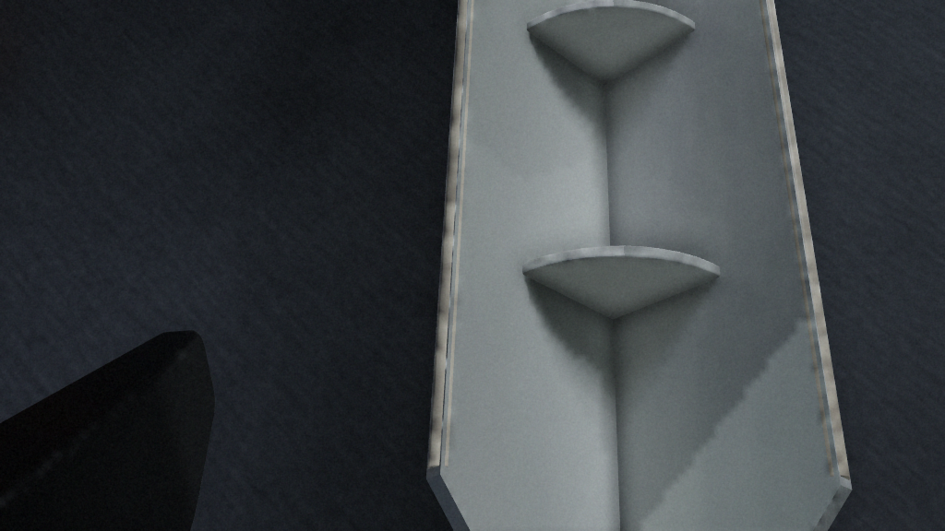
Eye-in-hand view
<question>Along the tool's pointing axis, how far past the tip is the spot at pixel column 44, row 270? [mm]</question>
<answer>It's 77 mm.</answer>
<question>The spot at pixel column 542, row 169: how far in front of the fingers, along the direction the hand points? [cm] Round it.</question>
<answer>The spot at pixel column 542, row 169: 3 cm.</answer>
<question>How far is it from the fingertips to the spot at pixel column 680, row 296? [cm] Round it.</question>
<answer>2 cm.</answer>
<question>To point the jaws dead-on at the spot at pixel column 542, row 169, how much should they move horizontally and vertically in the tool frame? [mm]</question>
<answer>Shift 3 mm left and 10 mm up.</answer>
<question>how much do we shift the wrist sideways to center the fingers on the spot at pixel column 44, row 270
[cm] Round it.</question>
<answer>Looks like 10 cm left.</answer>
